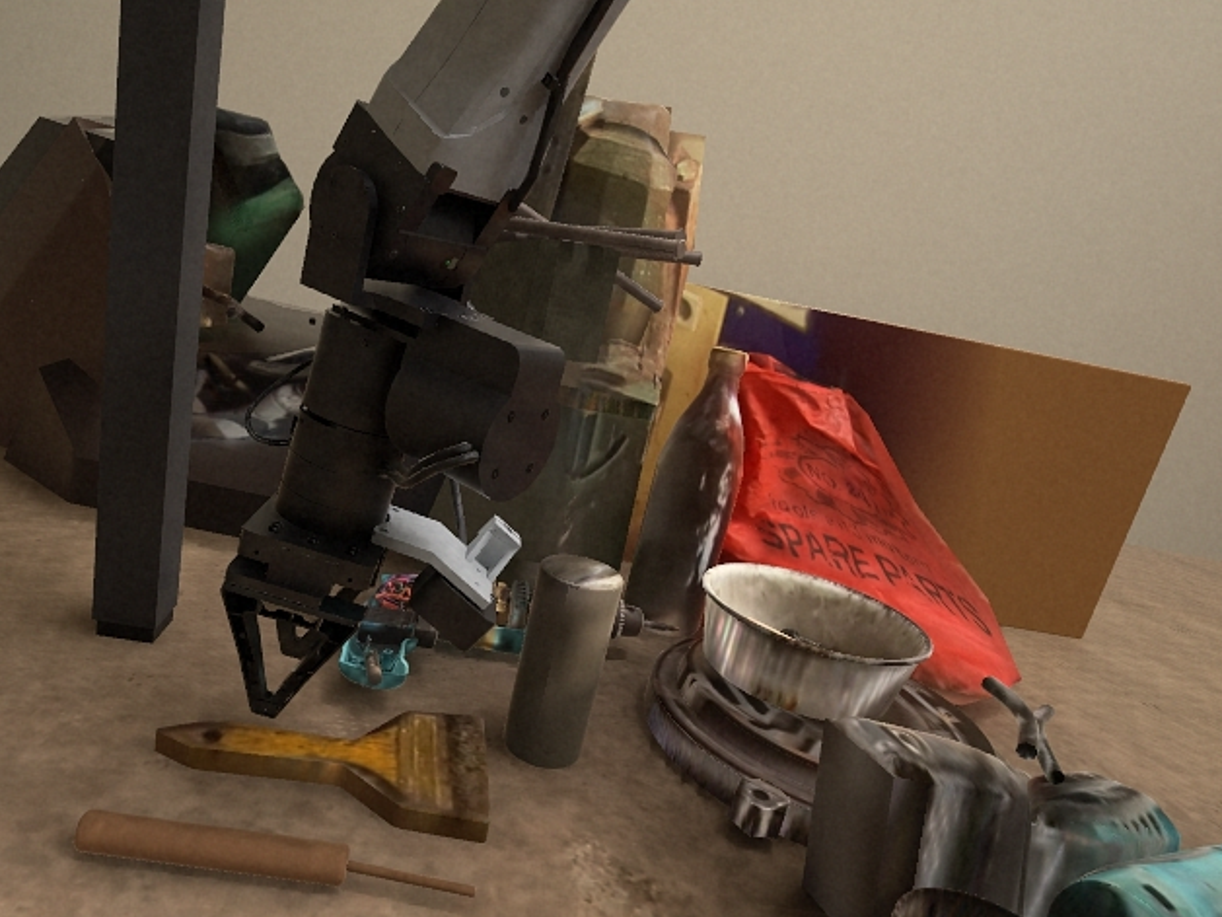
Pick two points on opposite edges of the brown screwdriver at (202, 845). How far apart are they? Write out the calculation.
Real size ≈ 16.2 cm
Edges: (76, 828), (431, 876)
Apparent size = √((431 − 76)² + (876 − 828)²) = 358 px
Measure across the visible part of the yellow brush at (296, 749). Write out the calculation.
Real size ≈ 18.3 cm
Edges: (163, 727), (488, 781)
Apparent size = √((488 − 163)² + (781 − 727)²) = 329 px
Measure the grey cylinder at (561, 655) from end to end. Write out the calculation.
Real size ≈ 13.2 cm
Edges: (534, 765), (586, 556)
Apparent size = √((586 − 534)² + (765 − 556)²) = 215 px
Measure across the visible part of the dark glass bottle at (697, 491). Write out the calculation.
Real size ≈ 7.3 cm
Edges: (652, 480), (735, 501)
Apparent size = √((735 − 652)² + (501 − 480)²) = 86 px
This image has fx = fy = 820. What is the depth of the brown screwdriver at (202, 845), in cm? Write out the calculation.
Depth = focal length × real size / apparent size = 820 × 16.2 / 358 = 37.1 cm
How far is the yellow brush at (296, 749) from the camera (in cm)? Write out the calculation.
Depth = focal length × real size / apparent size = 820 × 18.3 / 329 = 45.6 cm
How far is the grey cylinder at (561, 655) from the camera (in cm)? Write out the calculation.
Depth = focal length × real size / apparent size = 820 × 13.2 / 215 = 50.3 cm
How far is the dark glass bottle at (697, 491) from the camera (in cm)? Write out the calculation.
Depth = focal length × real size / apparent size = 820 × 7.3 / 86 = 69.6 cm
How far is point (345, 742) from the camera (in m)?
0.474
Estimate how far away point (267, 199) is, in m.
0.819
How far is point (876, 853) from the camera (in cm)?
39.3
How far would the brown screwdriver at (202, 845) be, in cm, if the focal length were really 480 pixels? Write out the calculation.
Depth = focal length × real size / apparent size = 480 × 16.2 / 358 = 21.7 cm
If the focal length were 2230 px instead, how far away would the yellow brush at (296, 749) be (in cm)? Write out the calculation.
Depth = focal length × real size / apparent size = 2230 × 18.3 / 329 = 124.0 cm
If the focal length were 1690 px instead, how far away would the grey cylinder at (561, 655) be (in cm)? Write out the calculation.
Depth = focal length × real size / apparent size = 1690 × 13.2 / 215 = 103.8 cm
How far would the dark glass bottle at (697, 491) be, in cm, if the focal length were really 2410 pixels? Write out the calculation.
Depth = focal length × real size / apparent size = 2410 × 7.3 / 86 = 204.6 cm
